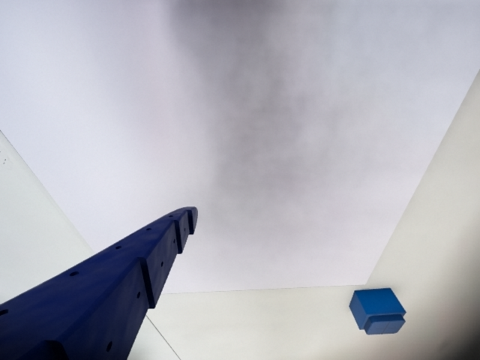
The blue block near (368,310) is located sixteen centimetres from the end effector's fingertips.
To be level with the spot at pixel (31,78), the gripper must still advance one centimetre.
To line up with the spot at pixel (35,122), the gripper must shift left.
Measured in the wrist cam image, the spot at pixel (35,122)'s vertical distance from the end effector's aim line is four centimetres up.
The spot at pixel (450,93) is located eleven centimetres from the end effector's fingertips.
